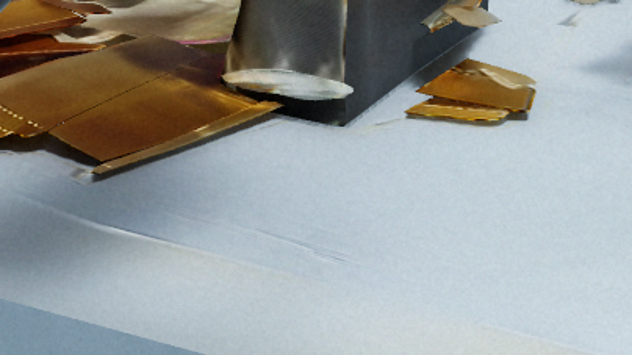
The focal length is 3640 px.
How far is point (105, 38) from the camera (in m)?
1.498
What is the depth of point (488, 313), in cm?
127.0
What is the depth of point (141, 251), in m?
1.305
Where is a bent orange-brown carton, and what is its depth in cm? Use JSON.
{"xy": [479, 85], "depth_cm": 146.1}
